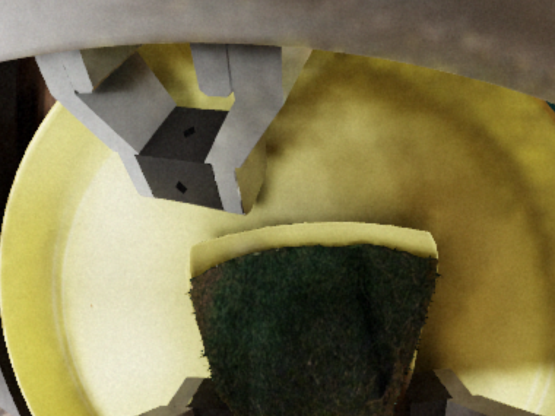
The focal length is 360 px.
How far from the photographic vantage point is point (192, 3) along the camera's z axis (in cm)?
3.5

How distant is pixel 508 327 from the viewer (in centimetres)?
7.8

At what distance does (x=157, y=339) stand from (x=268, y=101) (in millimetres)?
82

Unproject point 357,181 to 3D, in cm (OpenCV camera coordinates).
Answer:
(1.9, -0.7, 8.7)

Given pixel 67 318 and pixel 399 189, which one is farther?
pixel 67 318

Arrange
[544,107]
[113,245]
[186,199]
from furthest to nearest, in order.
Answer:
[113,245] → [186,199] → [544,107]

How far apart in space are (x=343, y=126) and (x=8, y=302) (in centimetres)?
12.0

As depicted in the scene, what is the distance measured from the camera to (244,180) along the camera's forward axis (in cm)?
7.6

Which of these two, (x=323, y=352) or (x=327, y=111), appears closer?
(x=323, y=352)

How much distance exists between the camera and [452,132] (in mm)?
81

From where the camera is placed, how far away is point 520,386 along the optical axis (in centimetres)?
7.7

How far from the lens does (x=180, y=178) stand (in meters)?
0.076

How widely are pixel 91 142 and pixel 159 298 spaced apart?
0.169 ft

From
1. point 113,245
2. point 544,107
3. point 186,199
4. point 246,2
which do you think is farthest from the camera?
point 113,245

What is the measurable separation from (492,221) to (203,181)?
0.229 feet

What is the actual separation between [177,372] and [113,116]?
0.249ft

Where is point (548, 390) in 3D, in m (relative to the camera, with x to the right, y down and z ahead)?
(0.077, 0.052, 0.073)

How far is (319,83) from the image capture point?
88 millimetres

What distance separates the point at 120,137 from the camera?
0.230 ft

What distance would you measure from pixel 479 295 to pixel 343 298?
0.142 ft

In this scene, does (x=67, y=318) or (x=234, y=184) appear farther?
(x=67, y=318)

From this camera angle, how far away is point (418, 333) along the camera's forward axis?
6.1 cm

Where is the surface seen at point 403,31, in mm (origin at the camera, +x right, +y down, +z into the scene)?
(12, -18, 31)
